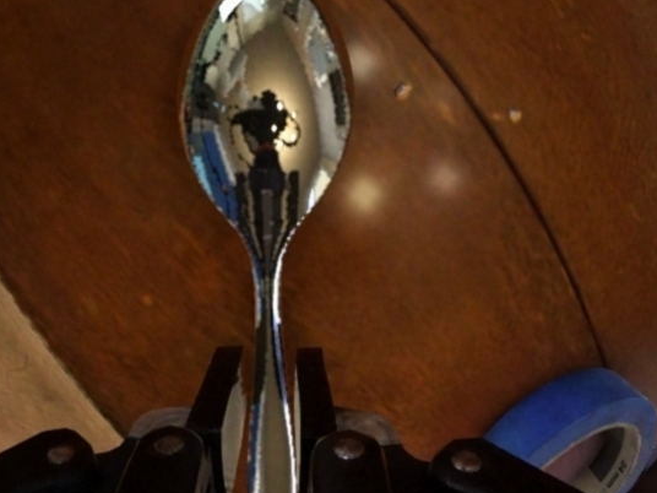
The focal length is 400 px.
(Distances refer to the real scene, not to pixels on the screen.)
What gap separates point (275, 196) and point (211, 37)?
0.126ft

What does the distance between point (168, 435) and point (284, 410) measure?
51 millimetres

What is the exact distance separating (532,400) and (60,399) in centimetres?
19.5

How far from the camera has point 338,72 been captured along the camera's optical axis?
81 mm

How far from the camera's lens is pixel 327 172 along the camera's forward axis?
0.085 metres

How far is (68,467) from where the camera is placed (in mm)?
45

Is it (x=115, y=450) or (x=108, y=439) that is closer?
(x=115, y=450)

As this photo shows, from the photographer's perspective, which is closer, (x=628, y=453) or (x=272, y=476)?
(x=272, y=476)

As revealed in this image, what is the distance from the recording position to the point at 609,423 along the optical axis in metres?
0.127

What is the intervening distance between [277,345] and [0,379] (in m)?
0.134

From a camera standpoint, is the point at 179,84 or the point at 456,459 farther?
the point at 179,84

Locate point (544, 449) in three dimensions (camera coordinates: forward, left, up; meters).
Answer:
(0.124, -0.085, -0.076)

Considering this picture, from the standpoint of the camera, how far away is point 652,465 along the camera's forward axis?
0.593 ft

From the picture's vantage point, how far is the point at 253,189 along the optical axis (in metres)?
0.081

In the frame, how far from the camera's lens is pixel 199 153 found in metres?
0.080

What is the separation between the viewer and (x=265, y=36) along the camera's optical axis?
0.246 ft

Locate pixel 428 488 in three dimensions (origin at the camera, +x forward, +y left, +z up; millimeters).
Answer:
(55, -17, -39)

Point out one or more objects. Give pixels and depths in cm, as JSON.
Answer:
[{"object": "blue masking tape", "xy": [550, 411], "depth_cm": 13.4}, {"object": "silver spoon", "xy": [255, 26], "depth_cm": 7.5}]
